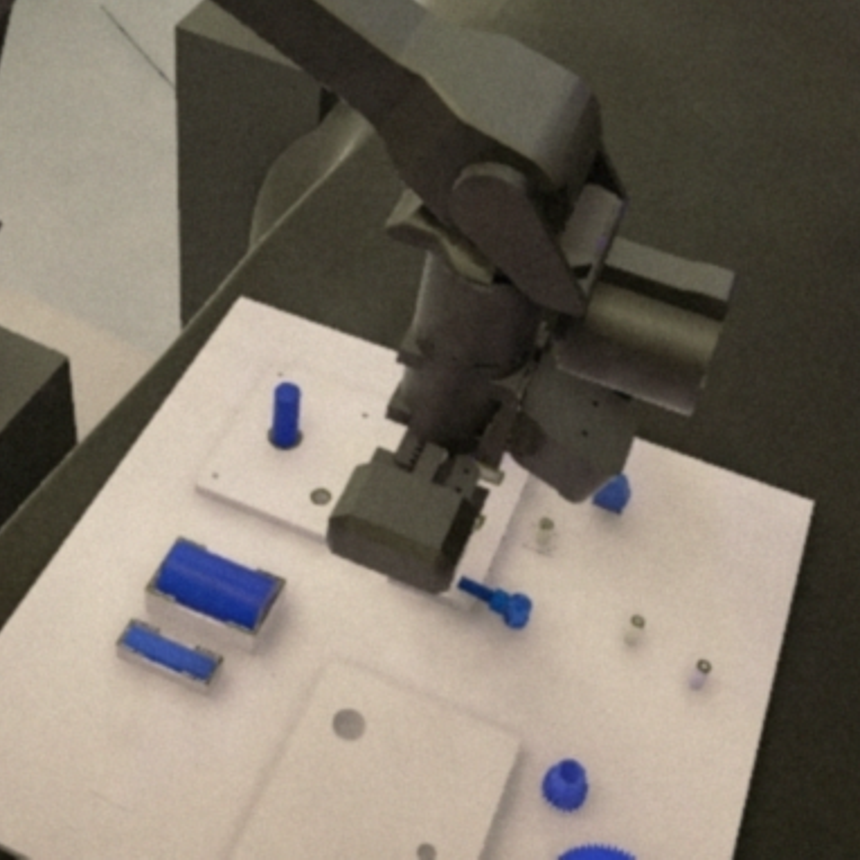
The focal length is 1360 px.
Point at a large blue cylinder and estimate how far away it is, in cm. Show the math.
Location: (192, 570)
Opposite edges: (164, 565), (266, 607)
Size in the image = √((266 - 164)² + (607 - 565)²) = 110 px
Real size ≈ 5.9 cm
Depth = focal length × real size / size in the image = 1360 × 5.9 / 110 = 72.9 cm
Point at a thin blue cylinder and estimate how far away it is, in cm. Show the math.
Location: (181, 654)
Opposite edges: (126, 636), (211, 672)
Size in the image = √((211 - 126)² + (672 - 636)²) = 92 px
Real size ≈ 5.0 cm
Depth = focal length × real size / size in the image = 1360 × 5.0 / 92 = 73.9 cm
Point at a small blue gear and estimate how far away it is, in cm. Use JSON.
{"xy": [561, 780], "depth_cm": 66.3}
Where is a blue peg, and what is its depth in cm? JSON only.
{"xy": [280, 406], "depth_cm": 78.9}
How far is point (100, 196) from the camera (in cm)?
212.3
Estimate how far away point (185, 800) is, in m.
0.665
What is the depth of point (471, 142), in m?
0.522
